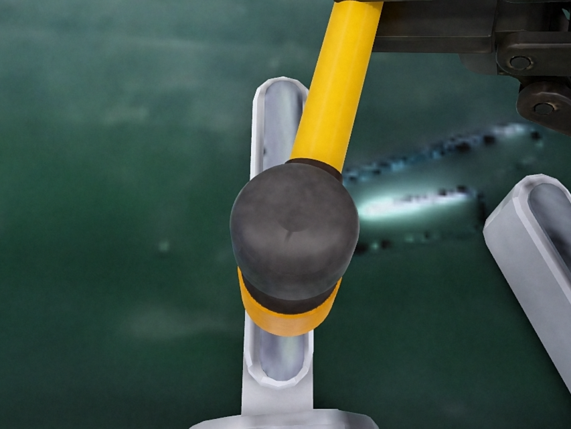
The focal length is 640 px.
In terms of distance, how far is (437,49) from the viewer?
0.162 meters

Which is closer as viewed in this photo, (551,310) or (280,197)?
(280,197)

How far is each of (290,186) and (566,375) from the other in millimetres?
161

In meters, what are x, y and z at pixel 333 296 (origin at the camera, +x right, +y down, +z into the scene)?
(0.011, 0.018, 0.142)

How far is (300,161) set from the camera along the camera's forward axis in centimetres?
13.8

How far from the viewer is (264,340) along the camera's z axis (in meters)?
0.187

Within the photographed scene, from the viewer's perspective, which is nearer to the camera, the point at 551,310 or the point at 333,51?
the point at 333,51

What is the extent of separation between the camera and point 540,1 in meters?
0.134

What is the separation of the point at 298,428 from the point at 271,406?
14 millimetres

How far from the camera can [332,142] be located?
0.141 meters

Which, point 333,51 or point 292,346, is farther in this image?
point 292,346

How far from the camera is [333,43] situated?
0.151m

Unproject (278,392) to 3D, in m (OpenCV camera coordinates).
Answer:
(-0.002, 0.054, 0.194)

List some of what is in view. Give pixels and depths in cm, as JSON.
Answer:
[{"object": "hammer", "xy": [309, 244], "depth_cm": 11.1}]

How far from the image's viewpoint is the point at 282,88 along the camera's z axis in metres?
0.219

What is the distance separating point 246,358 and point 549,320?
4.31 inches

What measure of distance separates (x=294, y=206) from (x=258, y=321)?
0.050 m

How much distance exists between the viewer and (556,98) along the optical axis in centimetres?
16.3
